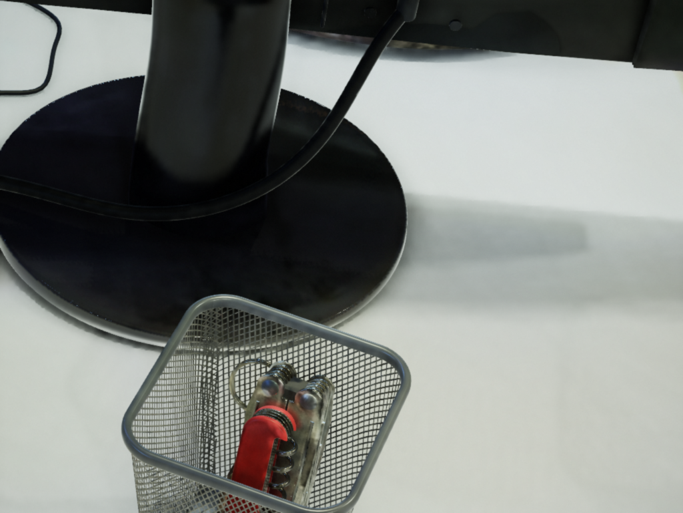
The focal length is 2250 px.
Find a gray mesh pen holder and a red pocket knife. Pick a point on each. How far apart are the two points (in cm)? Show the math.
Gray mesh pen holder: pixel (210, 483), depth ≈ 86.5 cm
Red pocket knife: pixel (255, 475), depth ≈ 92.1 cm
Offset across the image ≈ 1.5 cm
Depth offset = 92.1 − 86.5 = 5.6 cm
Distance = √(offset across the image² + depth offset²) = √(1.5² + 5.6²) = 5.8 cm
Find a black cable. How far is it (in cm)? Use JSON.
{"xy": [369, 62], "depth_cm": 106.0}
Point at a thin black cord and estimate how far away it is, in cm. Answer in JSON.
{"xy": [4, 92], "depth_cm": 117.7}
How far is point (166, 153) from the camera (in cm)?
106.9
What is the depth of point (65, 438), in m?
1.014
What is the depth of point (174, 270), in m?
1.080
